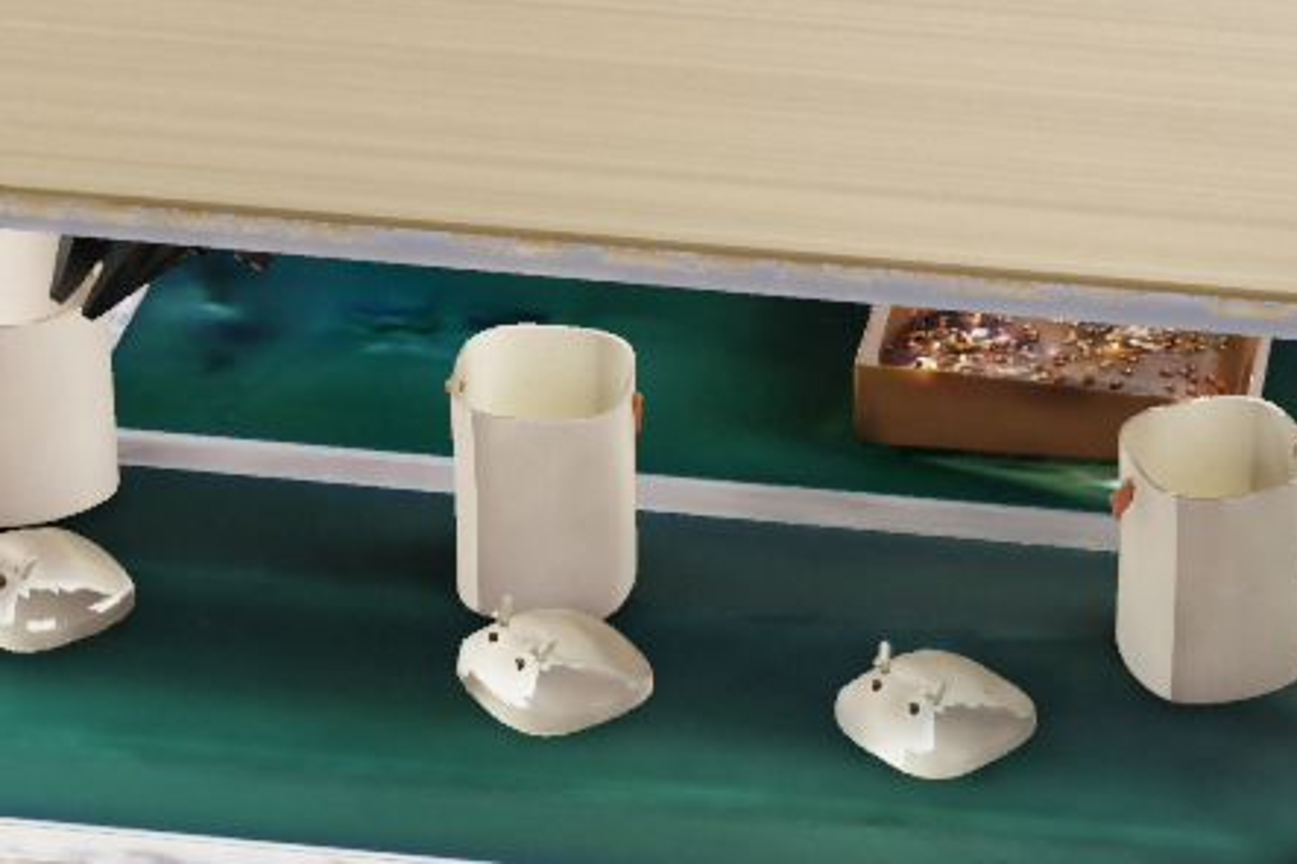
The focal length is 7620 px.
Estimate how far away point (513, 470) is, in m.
4.398
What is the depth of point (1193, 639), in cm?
436.5
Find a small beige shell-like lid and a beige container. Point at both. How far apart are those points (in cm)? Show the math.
Small beige shell-like lid: at (932, 704), depth ≈ 431.8 cm
Beige container: at (560, 534), depth ≈ 441.9 cm
Offset in the image plane ≈ 23.5 cm
Depth offset = 441.9 - 431.8 = 10.1 cm
Straight-line distance = √(offset in the image plane² + depth offset²) = √(23.5² + 10.1²) = 25.6 cm
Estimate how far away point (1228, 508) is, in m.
4.319
